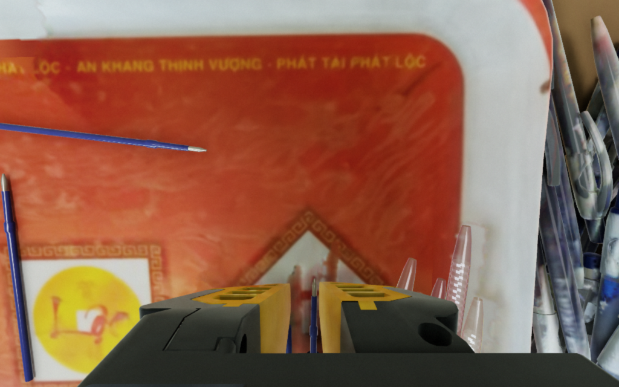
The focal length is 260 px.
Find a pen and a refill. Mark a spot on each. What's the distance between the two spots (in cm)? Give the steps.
Pen: pixel (580, 169), depth ≈ 11.5 cm
Refill: pixel (7, 204), depth ≈ 12.6 cm
Difference across the image ≈ 27.1 cm
Depth difference = 12.6 - 11.5 = 1.1 cm
Distance = sqrt(difference across the image^2 + depth difference^2) = sqrt(27.1^2 + 1.1^2) = 27.1 cm
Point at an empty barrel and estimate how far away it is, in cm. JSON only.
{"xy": [462, 272], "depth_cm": 11.7}
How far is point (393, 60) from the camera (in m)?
0.122
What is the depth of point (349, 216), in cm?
12.8
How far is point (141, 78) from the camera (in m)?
0.123
